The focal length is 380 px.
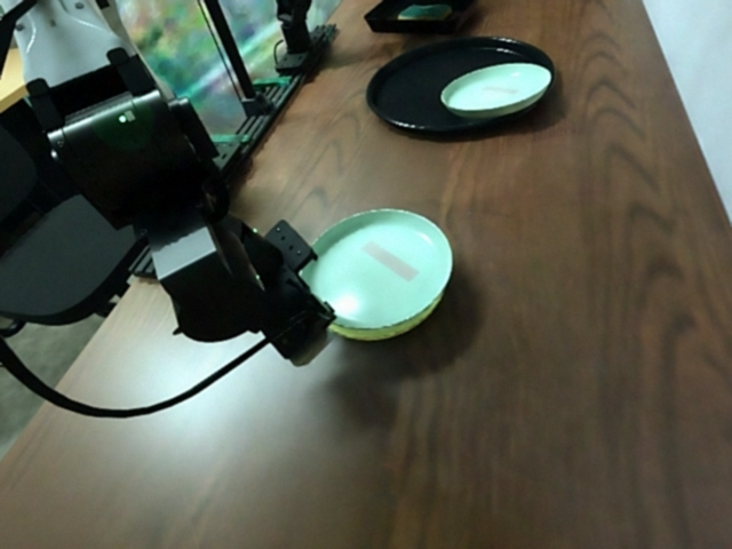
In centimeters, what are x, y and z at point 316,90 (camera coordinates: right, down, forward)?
(-11.6, -42.9, 89.3)

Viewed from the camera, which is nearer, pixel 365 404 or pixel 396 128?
pixel 365 404

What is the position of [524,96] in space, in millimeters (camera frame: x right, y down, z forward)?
(278, -312, 670)

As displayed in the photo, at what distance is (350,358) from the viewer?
0.45m

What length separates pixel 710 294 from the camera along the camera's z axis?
418mm

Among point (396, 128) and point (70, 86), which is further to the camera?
point (396, 128)

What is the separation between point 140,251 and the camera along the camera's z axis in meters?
1.11

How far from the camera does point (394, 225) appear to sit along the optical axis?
522 millimetres

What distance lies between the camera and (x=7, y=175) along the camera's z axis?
1154 millimetres

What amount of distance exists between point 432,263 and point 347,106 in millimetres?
508

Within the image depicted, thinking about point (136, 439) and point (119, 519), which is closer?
point (119, 519)

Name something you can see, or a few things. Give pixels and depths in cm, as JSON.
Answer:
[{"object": "pale green plate", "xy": [523, 79], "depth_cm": 72.0}]

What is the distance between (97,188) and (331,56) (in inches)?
36.59

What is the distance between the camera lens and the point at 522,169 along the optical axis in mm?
597

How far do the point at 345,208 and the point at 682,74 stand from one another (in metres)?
0.60

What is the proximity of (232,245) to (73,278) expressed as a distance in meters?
1.06

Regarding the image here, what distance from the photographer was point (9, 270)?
1.12m

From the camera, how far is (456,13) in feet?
3.22
